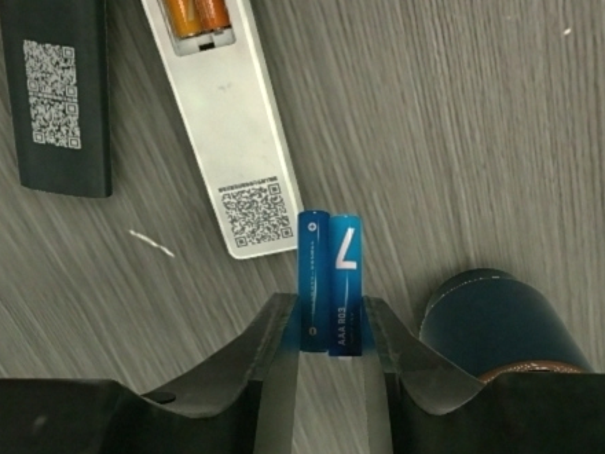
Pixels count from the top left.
measured fingertip distance to the black remote control near (59, 54)	144 millimetres.
the white remote control near (241, 110) distance along gripper axis	84 millimetres.
the white remote control near (241, 110) horizontal side vs hand	Left.
end effector approach distance the spot at (400, 85)	106 millimetres.
left or right from the gripper to the spot at (299, 174)	Left.
the spot at (299, 174) forward separation from the jaw tips along the approach axis	90 millimetres.
